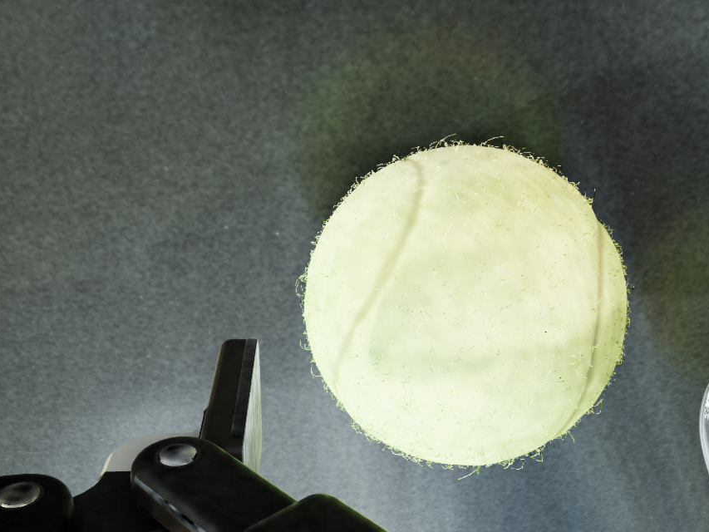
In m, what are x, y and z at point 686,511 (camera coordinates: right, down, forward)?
(0.109, 0.080, 0.295)

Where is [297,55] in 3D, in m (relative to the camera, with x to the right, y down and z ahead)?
(-0.013, -0.046, 0.196)

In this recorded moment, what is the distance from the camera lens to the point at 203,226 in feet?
0.72

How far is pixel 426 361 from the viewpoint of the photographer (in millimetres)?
165

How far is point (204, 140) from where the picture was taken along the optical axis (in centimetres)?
20.7

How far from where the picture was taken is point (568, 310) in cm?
16.6

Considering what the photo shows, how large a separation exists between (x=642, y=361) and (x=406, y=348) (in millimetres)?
115

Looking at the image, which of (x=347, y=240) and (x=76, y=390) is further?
(x=76, y=390)

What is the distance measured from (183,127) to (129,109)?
0.01 meters

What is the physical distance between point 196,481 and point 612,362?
4.00 inches

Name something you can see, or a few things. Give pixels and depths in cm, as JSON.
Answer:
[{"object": "green ball", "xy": [489, 312], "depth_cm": 16.2}]

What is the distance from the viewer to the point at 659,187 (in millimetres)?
221

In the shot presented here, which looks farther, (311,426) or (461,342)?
(311,426)

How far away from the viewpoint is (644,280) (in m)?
0.24

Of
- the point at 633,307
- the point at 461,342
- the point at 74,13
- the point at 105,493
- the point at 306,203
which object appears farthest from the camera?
the point at 633,307

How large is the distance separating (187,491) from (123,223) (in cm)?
12.5

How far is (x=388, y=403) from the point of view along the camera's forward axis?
17.3cm

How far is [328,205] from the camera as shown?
0.22m
